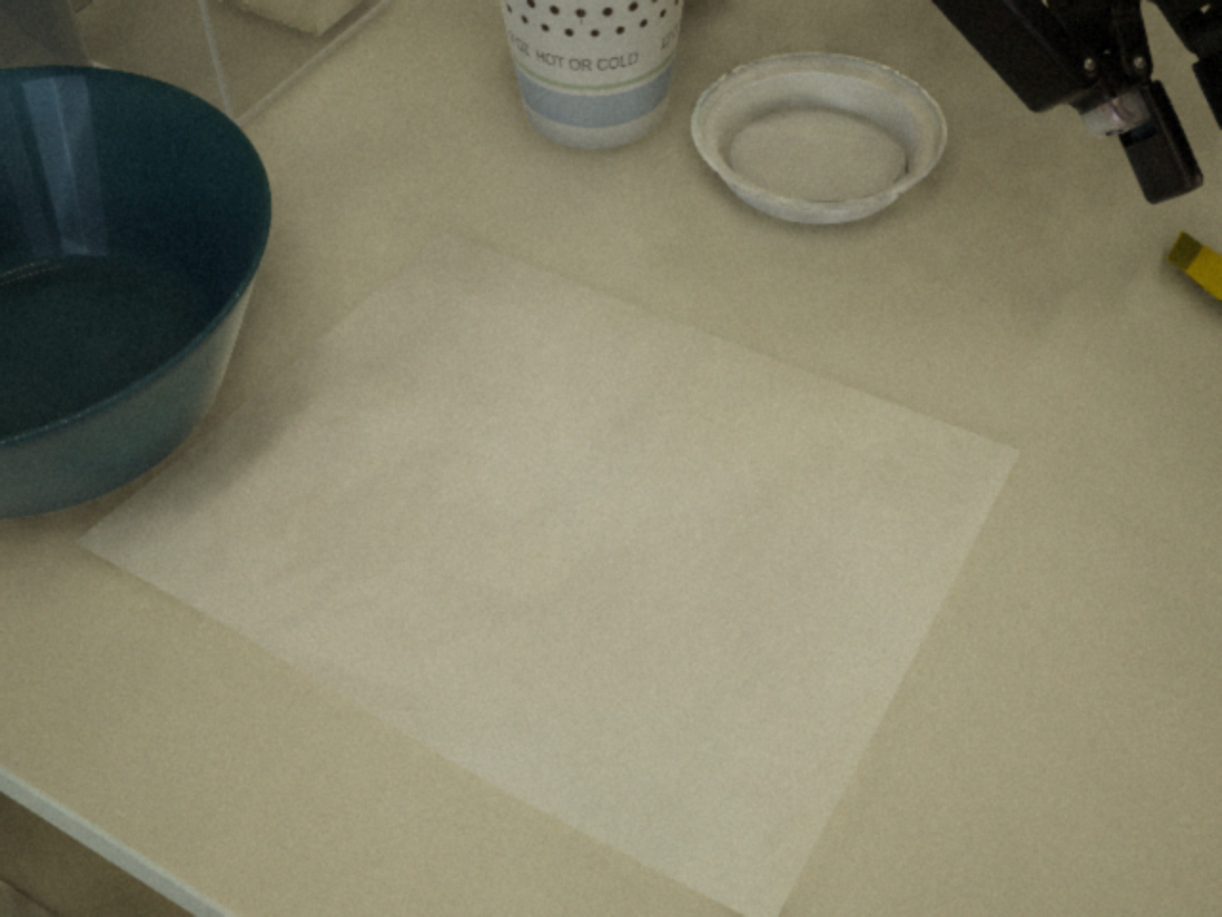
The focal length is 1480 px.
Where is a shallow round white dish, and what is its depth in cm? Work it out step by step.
Pixel: (802, 115)
Edges: (693, 137), (946, 137)
Size in pixels = 946 − 693 = 253 px
True size ≈ 9.4 cm
Distance from the camera = focal length × true size ÷ size in pixels = 1480 × 9.4 ÷ 253 = 55.0 cm
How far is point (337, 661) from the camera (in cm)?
42.4
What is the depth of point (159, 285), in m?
0.524
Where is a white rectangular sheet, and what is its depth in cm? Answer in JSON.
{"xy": [766, 600], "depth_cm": 43.4}
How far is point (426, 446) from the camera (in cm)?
47.6
